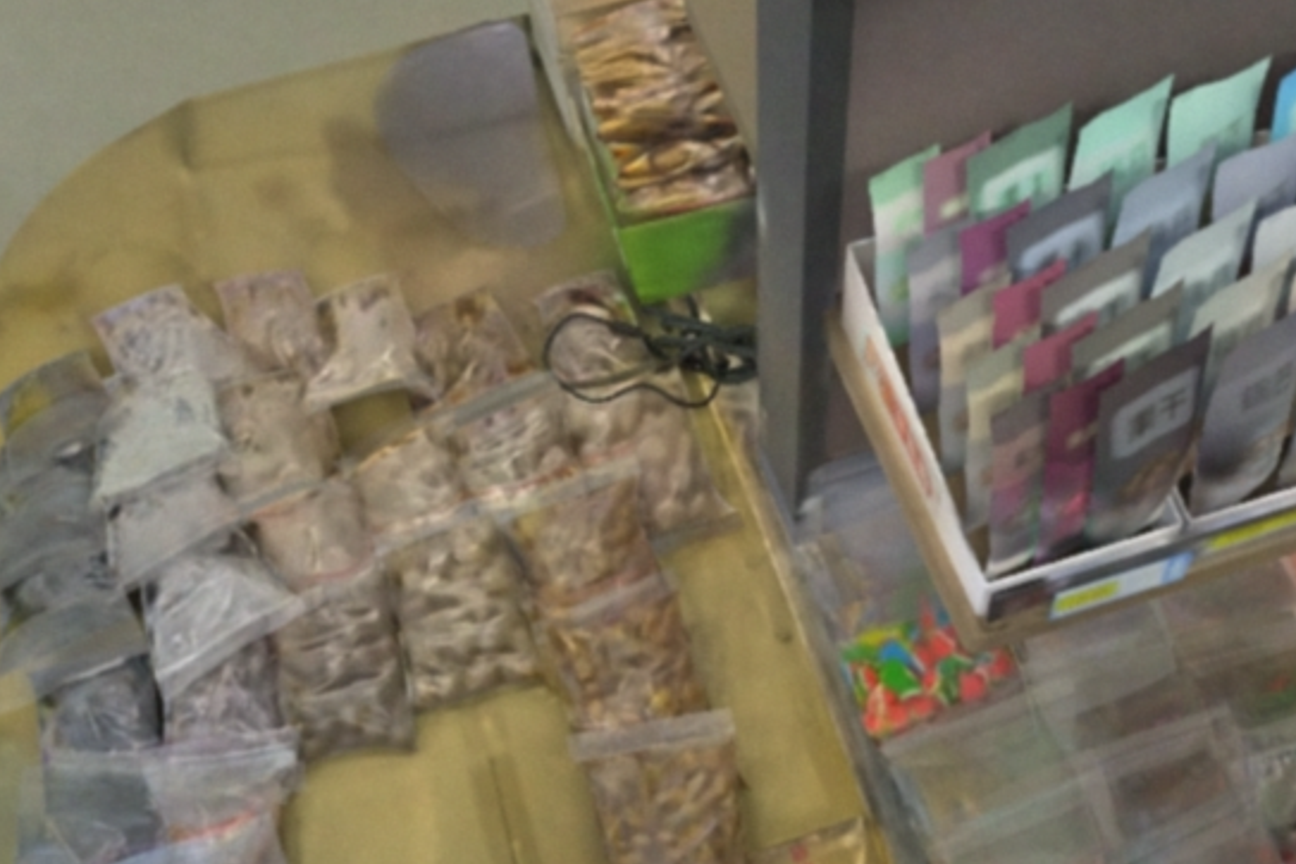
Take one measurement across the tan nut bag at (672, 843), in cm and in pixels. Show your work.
Actual size ≈ 11.7 cm
Opposite edges: (604, 856), (746, 831)
Apparent size = √((746 − 604)² + (856 − 831)²) = 144 px
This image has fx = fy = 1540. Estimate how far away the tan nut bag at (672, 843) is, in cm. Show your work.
Depth = focal length × actual size / apparent size = 1540 × 11.7 / 144 = 125.1 cm
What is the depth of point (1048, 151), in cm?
102.2
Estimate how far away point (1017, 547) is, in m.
0.969
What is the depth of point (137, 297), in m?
1.616
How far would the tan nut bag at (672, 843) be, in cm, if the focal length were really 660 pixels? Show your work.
Depth = focal length × actual size / apparent size = 660 × 11.7 / 144 = 53.6 cm
